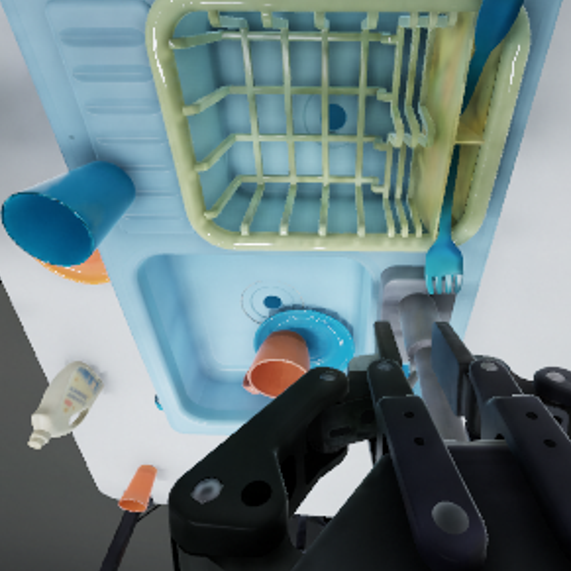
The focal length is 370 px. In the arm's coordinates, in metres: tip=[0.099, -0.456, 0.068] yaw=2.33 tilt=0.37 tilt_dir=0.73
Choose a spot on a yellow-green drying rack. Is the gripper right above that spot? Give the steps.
Yellow-green drying rack: at (456, 2)
Spot straight below the gripper: (390, 242)
Offset right in the picture ≈ 0.019 m
Offset up in the picture ≈ 0.126 m
Picture right, in the arm's axes = (cos(yaw), sin(yaw)) = (cos(2.33), sin(2.33)) = (-0.688, 0.725)
Picture up, in the arm's axes = (-sin(yaw), cos(yaw)) = (-0.725, -0.688)
Move = offset right · picture right + offset up · picture up = 0.019 · (-0.688, 0.725) + 0.126 · (-0.725, -0.688) = (-0.104, -0.073) m
New position = tip + move = (0.099, -0.456) + (-0.104, -0.073) = (-0.005, -0.529) m
Distance to move = √((-0.104)² + (-0.073)²) = 0.127 m
Lined up (within 0.02 m)? 0.127 ≥ 0.02, so no
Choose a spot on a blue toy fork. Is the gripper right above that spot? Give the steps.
Blue toy fork: at (450, 256)
Spot straight below the gripper: (390, 242)
Offset right in the picture ≈ 0.035 m
Offset up in the picture ≈ -0.005 m
Picture right, in the arm's axes = (cos(yaw), sin(yaw)) = (cos(2.33), sin(2.33)) = (-0.688, 0.725)
Picture up, in the arm's axes = (-sin(yaw), cos(yaw)) = (-0.725, -0.688)
Move = offset right · picture right + offset up · picture up = 0.035 · (-0.688, 0.725) + (-0.005) · (-0.725, -0.688) = (-0.020, 0.029) m
New position = tip + move = (0.099, -0.456) + (-0.020, 0.029) = (0.079, -0.427) m
Distance to move = √((-0.020)² + 0.029²) = 0.035 m
Lined up (within 0.02 m)? 0.035 ≥ 0.02, so no
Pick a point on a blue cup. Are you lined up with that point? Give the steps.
Blue cup: at (63, 220)
Spot straight below the gripper: (390, 242)
Offset right in the picture ≈ -0.183 m
Offset up in the picture ≈ 0.029 m
Picture right, in the arm's axes = (cos(yaw), sin(yaw)) = (cos(2.33), sin(2.33)) = (-0.688, 0.725)
Picture up, in the arm's axes = (-sin(yaw), cos(yaw)) = (-0.725, -0.688)
Move = offset right · picture right + offset up · picture up = -0.183 · (-0.688, 0.725) + 0.029 · (-0.725, -0.688) = (0.105, -0.153) m
New position = tip + move = (0.099, -0.456) + (0.105, -0.153) = (0.204, -0.609) m
Distance to move = √(0.105² + (-0.153)²) = 0.186 m
Lined up (within 0.02 m)? 0.186 ≥ 0.02, so no
